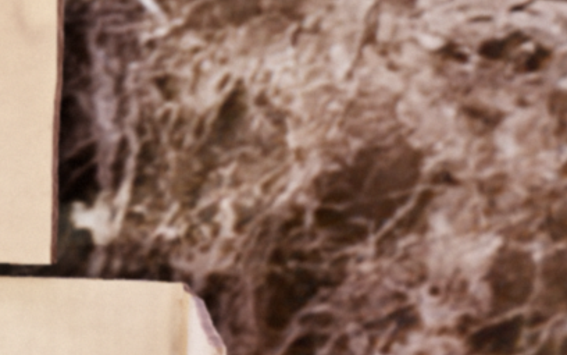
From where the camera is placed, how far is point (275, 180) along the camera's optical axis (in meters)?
0.124

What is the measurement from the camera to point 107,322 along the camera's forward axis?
0.378 feet

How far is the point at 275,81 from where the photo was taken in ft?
0.410

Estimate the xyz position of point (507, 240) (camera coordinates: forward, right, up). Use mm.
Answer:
(121, 37, -10)

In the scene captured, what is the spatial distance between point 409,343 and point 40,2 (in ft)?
0.267

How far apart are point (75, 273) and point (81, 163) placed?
0.065 feet

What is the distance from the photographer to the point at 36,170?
0.354ft

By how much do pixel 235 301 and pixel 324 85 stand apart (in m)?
0.040

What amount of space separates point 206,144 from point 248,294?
0.027m

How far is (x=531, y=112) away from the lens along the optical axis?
122 millimetres

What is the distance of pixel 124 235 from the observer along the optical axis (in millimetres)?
126

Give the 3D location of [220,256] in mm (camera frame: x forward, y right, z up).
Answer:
(124, -11, -14)

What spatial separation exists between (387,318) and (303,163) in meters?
0.030

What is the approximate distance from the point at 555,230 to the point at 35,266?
0.295 ft

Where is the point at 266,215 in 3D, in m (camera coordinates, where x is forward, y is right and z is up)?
(0.124, -0.003, -0.007)

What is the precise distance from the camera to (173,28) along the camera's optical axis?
0.127m

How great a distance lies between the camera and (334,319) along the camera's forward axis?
0.123 m

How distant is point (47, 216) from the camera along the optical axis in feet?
0.348
